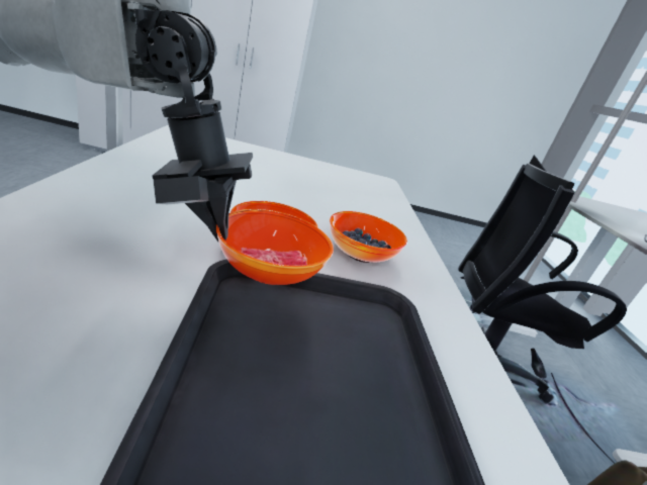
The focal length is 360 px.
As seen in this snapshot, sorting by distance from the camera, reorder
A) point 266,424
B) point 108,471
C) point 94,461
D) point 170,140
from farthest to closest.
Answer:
point 170,140
point 266,424
point 94,461
point 108,471

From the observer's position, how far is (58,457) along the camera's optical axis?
28.7 centimetres

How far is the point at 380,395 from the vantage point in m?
0.415

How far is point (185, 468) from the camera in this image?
29.8 cm

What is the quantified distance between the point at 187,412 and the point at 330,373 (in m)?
0.160

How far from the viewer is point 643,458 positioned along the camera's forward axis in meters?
1.445

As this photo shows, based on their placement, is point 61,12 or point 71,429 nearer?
point 71,429

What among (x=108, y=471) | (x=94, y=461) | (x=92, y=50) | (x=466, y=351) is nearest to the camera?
(x=108, y=471)

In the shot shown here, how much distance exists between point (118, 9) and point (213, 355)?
1.197 ft

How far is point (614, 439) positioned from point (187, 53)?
2075mm

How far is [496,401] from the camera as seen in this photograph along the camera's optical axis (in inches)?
17.97

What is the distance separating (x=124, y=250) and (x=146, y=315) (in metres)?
0.155

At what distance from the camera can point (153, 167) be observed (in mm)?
857

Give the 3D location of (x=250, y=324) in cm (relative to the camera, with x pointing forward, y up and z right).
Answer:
(46.5, -10.5, -9.3)

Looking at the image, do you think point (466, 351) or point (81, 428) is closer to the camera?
point (81, 428)

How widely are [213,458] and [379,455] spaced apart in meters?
0.154

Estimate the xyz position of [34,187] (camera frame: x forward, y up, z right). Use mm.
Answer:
(643, 97, -509)

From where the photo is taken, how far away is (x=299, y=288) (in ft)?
1.840

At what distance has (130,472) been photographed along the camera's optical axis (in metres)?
0.276

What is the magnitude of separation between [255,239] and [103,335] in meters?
0.220

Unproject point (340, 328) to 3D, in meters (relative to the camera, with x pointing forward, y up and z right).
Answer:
(0.501, -0.119, 0.023)

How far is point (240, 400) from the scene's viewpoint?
366 millimetres

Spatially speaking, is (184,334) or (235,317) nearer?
(184,334)
